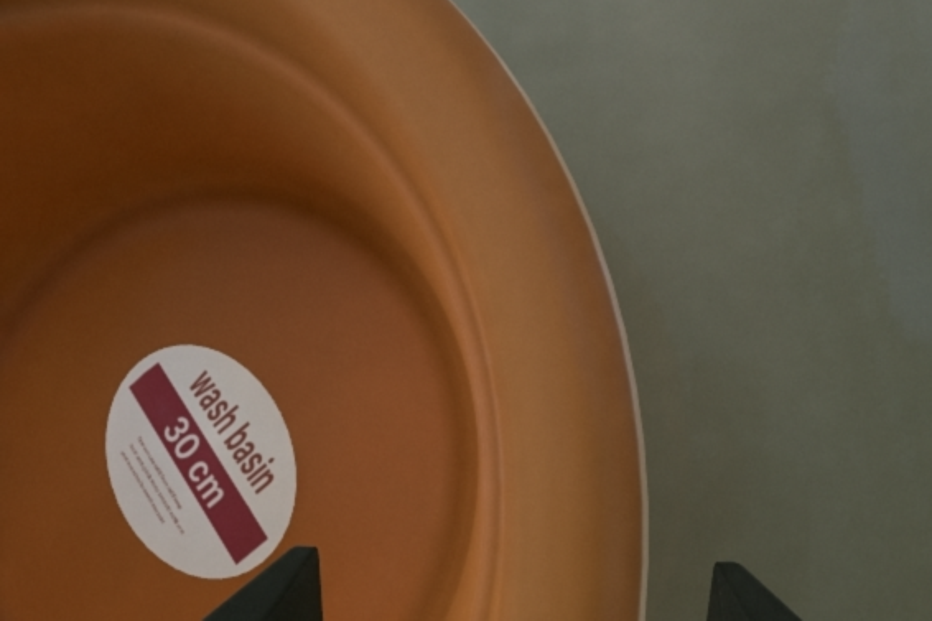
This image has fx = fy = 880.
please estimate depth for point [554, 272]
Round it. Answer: 15 cm
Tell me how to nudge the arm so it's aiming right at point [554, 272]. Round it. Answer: 1 cm to the right / 2 cm up
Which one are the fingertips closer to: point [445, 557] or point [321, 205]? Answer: Point [445, 557]
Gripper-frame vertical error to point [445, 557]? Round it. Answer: 10 cm down
